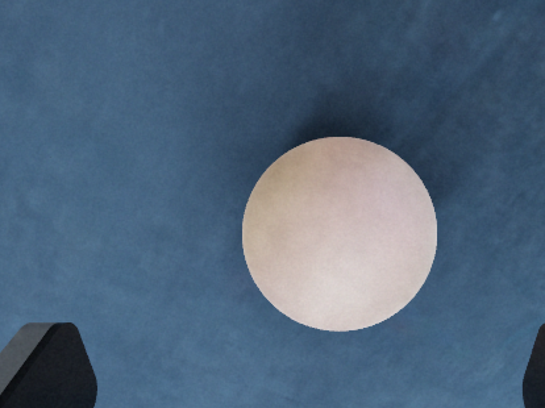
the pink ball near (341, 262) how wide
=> To grasp the pink ball near (341, 262), the gripper must open about 5.8 centimetres.
